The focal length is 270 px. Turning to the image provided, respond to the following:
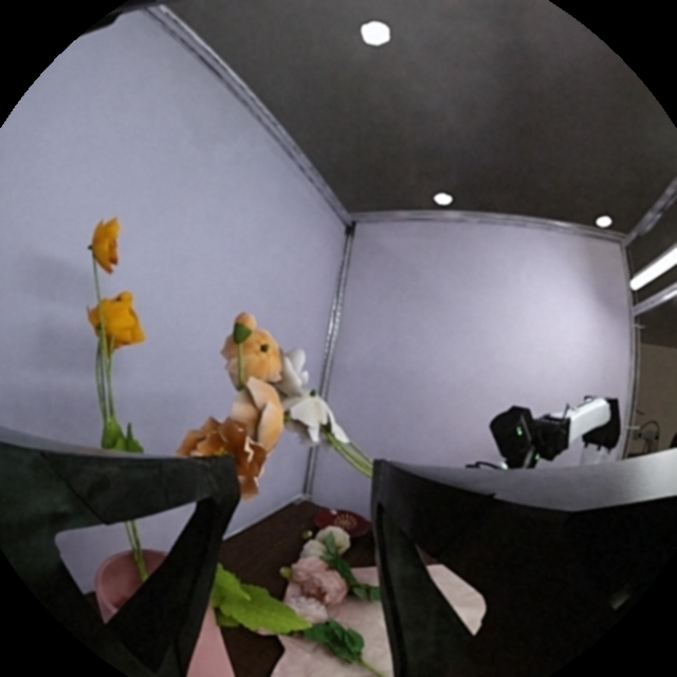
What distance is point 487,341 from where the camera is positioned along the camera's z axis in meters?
0.732

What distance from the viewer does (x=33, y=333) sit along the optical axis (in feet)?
0.604

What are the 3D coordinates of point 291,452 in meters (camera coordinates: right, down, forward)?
(-0.142, 0.344, 0.773)

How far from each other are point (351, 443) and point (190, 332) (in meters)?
0.344

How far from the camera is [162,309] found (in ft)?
1.229

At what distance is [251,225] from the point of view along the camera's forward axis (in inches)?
20.99

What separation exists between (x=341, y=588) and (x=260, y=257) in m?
0.702

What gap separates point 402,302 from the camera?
0.857 meters

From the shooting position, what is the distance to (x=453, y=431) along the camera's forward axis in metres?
0.729

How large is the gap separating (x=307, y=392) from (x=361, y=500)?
2.484ft

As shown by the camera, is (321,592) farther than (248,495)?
Yes

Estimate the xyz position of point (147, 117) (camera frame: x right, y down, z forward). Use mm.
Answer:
(-301, -348, 256)

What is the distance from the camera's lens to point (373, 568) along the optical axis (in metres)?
0.462

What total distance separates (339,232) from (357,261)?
124 millimetres

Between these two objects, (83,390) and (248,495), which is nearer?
(248,495)

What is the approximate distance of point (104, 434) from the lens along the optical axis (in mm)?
144

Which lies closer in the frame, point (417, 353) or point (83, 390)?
point (83, 390)
